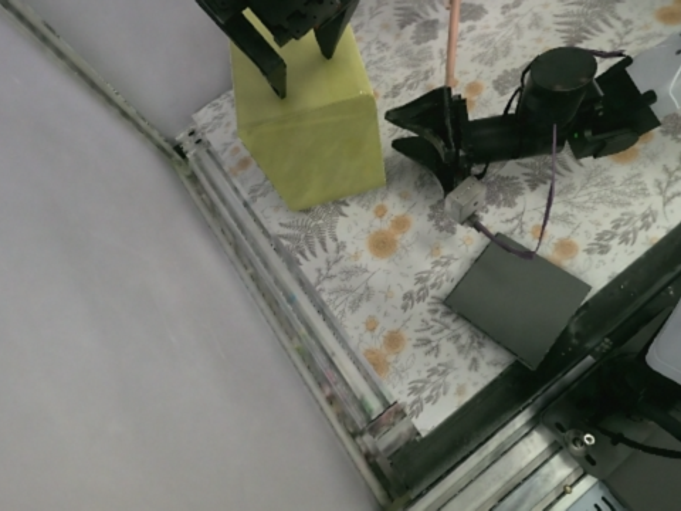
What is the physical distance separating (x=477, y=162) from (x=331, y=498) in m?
0.407

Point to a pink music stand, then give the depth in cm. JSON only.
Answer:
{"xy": [450, 70], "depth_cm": 48.7}

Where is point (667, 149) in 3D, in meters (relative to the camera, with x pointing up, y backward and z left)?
(0.148, -0.437, -0.458)

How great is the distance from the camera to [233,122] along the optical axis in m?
0.629

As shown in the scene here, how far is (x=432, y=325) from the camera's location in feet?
1.374

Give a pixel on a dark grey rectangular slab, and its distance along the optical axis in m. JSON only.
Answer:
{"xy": [507, 295], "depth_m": 0.399}

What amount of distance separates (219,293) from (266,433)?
7.70 inches

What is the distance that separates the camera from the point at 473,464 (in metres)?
0.357

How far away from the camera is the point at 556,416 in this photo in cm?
33.7

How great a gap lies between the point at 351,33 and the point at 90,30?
15.81 inches

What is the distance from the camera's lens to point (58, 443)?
13.3 cm

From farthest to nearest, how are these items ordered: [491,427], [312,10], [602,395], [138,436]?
[491,427]
[602,395]
[312,10]
[138,436]

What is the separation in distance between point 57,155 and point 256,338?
0.277 m

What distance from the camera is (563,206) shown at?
1.438ft

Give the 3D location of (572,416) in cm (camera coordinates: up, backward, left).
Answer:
(-17.1, -33.4, -24.6)

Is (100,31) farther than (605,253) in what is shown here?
Yes

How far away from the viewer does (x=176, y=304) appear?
0.977 ft

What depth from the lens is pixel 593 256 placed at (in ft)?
1.338

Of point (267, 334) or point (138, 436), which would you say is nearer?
point (138, 436)
